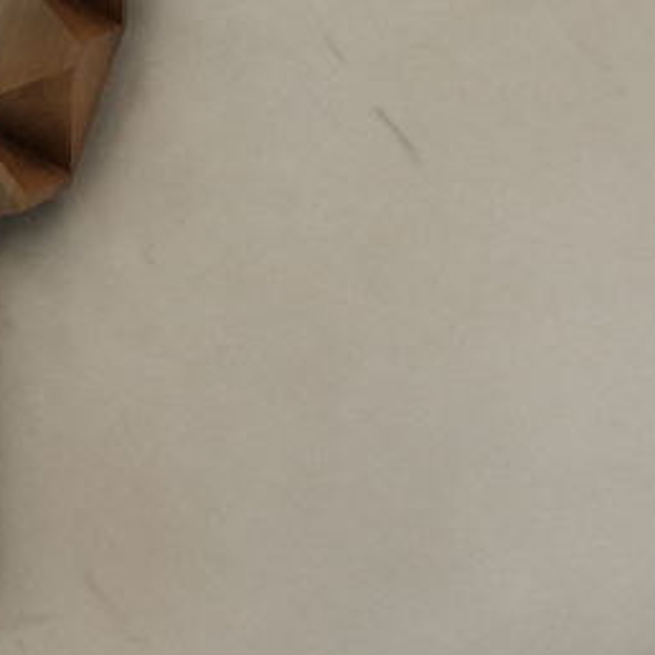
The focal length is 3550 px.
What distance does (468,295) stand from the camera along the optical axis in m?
0.652

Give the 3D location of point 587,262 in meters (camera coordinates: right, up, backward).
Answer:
(0.048, 0.012, -0.651)

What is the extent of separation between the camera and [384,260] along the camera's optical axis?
25.83 inches

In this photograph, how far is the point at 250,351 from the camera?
0.652 meters

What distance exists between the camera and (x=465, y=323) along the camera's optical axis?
0.649 metres

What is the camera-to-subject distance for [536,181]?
65.9 cm

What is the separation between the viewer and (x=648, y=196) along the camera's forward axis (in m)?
0.655

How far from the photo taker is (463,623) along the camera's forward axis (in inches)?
24.70

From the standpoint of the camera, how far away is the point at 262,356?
0.651 m

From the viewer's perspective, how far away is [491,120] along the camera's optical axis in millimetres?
665
